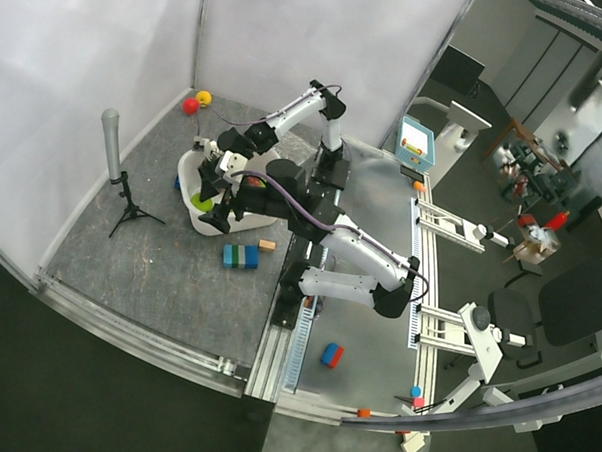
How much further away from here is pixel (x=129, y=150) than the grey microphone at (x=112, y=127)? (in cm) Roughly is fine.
41
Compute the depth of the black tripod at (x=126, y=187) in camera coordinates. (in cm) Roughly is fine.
73
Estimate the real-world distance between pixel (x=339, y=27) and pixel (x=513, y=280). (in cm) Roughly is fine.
182
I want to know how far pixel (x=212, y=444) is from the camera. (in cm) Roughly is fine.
111
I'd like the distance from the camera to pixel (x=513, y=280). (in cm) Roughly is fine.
160
